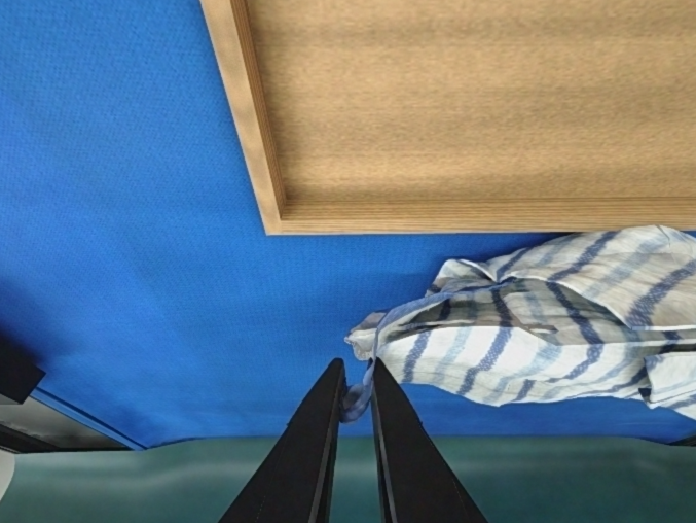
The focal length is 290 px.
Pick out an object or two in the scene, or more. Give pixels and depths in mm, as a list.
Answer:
- wooden tray wall [222,22]: 80 mm

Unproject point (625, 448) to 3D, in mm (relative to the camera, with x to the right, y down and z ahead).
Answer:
(462, 308, 464)

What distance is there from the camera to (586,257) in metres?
0.128

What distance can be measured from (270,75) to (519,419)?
50.0 centimetres

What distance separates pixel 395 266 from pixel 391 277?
0.011 m

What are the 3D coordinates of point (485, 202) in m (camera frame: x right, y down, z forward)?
(0.068, -0.029, 0.136)

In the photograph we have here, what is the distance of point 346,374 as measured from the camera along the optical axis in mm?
299

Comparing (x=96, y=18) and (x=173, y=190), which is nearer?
(x=96, y=18)

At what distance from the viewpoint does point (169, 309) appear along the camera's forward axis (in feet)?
0.723

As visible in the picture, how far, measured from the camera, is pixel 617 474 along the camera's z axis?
45.7 cm

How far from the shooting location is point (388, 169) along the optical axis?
0.129 m

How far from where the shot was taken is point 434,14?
0.090 m

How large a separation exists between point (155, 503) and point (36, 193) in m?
0.488

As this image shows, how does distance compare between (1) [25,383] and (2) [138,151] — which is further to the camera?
(1) [25,383]

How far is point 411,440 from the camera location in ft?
0.248

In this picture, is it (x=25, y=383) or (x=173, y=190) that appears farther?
(x=25, y=383)

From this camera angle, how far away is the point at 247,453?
0.459 m

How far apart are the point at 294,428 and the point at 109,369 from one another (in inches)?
12.10
